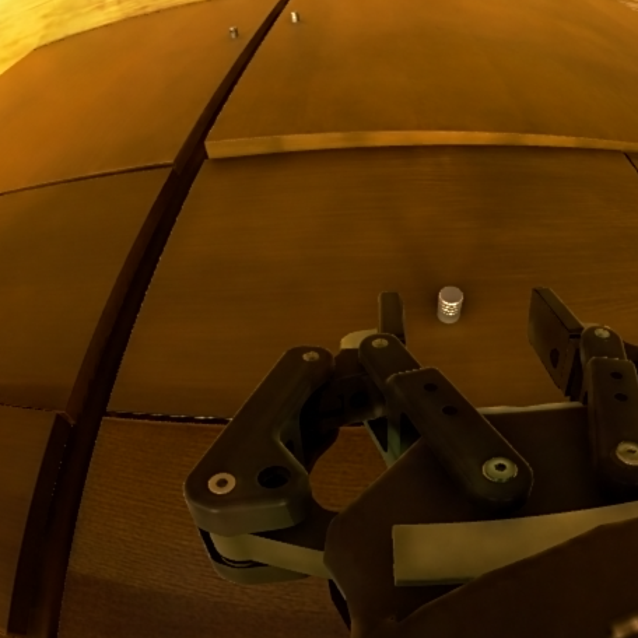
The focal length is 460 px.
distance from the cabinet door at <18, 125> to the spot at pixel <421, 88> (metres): 0.54
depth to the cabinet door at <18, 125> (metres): 0.50
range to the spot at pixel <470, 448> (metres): 0.07
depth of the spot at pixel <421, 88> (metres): 0.36
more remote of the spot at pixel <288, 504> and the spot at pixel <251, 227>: spot at pixel <251, 227>
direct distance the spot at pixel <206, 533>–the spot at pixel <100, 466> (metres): 0.14
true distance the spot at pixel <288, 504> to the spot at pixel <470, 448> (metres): 0.03
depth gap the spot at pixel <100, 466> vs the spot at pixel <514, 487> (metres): 0.13
